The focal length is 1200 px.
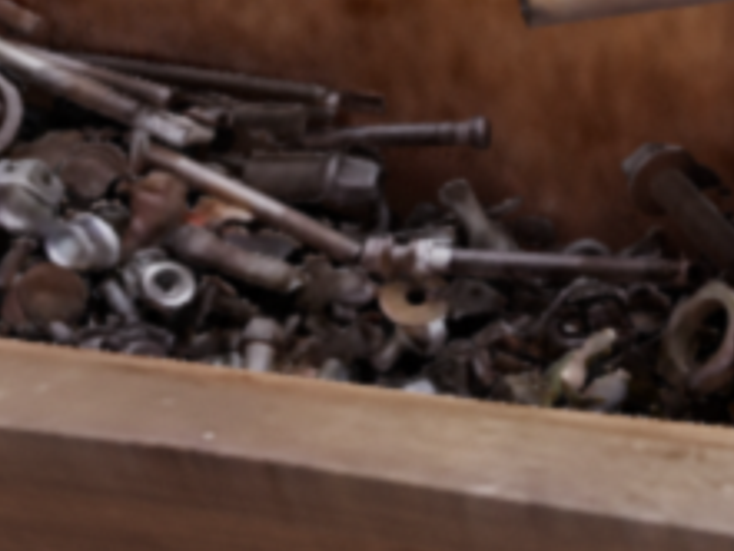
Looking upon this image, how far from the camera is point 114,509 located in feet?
0.788

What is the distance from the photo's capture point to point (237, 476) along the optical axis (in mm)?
220

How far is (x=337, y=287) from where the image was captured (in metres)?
0.418

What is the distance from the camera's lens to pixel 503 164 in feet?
1.409

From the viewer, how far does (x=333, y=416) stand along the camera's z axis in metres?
0.223

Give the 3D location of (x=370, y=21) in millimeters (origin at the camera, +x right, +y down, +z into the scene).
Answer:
(2, -84, 406)

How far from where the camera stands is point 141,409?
0.231 meters

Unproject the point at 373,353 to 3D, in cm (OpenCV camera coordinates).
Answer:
(0.3, 2.6, 40.8)

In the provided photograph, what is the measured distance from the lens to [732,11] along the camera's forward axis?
1.179ft

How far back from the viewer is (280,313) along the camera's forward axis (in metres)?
0.439

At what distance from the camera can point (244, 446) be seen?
21.9cm
